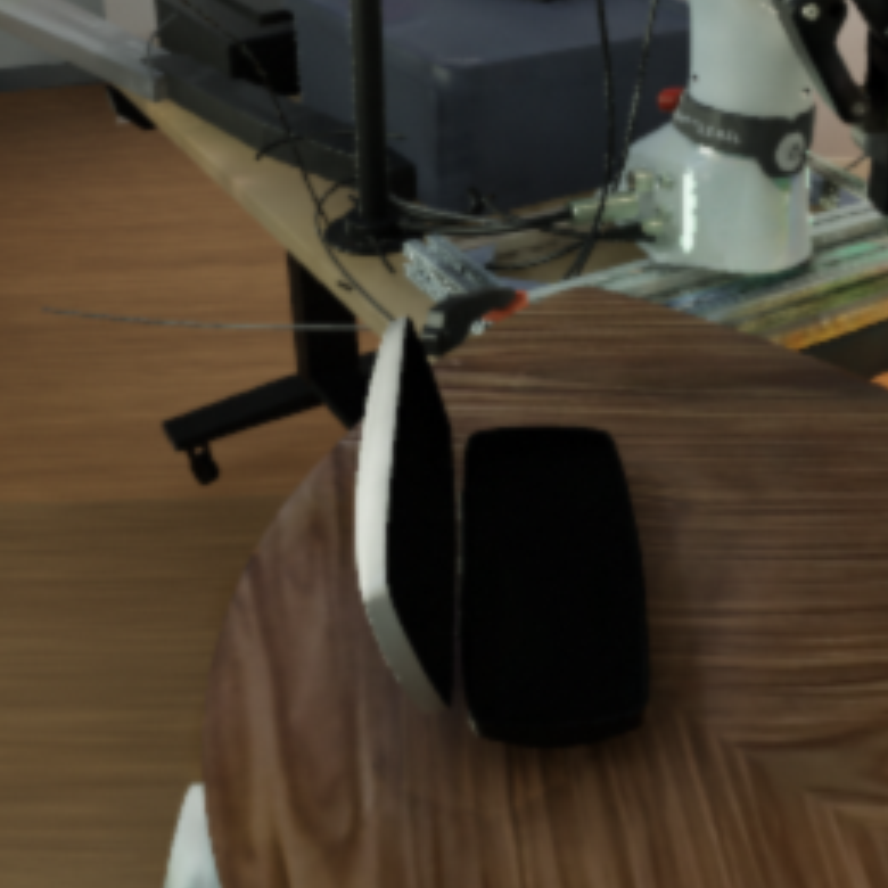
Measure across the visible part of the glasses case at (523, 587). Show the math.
Real size ≈ 6.6 cm
Edges: (458, 587), (644, 587)
Size in the image = 644 - 458 = 186 px
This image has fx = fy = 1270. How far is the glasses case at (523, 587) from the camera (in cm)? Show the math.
Distance = focal length · real size / size in the image = 1270 · 6.6 / 186 = 45.1 cm
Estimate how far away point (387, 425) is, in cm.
41.1
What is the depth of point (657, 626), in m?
0.45
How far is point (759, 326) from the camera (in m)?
1.10
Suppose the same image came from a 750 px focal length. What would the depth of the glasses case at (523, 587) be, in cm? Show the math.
Distance = focal length · real size / size in the image = 750 · 6.6 / 186 = 26.6 cm
